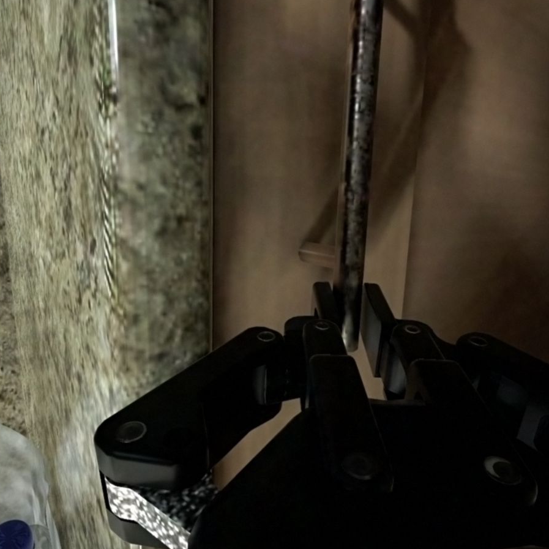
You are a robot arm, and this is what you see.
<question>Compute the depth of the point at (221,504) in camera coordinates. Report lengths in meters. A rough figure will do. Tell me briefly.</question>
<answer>The point at (221,504) is at a depth of 0.07 m.</answer>
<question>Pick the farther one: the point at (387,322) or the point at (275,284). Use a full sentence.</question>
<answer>Of the point at (387,322) and the point at (275,284), the more remote from the camera is the point at (275,284).</answer>
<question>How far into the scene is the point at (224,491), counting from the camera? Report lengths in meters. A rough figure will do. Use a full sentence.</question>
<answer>In camera coordinates, the point at (224,491) has a depth of 0.07 m.</answer>
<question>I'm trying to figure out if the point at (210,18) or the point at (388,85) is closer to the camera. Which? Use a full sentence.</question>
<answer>In this photo, of the point at (210,18) and the point at (388,85), the one closer to the camera is the point at (210,18).</answer>
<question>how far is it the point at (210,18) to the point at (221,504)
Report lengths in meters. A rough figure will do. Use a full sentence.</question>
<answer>The segment joining the point at (210,18) and the point at (221,504) has a length of 0.13 m.</answer>
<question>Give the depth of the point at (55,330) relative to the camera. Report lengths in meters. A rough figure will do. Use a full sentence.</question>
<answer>The camera is separated from the point at (55,330) by 0.24 m.</answer>
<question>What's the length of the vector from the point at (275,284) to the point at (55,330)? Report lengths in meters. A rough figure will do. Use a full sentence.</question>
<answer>The segment joining the point at (275,284) and the point at (55,330) has a length of 0.14 m.</answer>
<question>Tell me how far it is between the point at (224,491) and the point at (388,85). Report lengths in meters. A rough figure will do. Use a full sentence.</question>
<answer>The distance from the point at (224,491) to the point at (388,85) is 0.19 m.</answer>
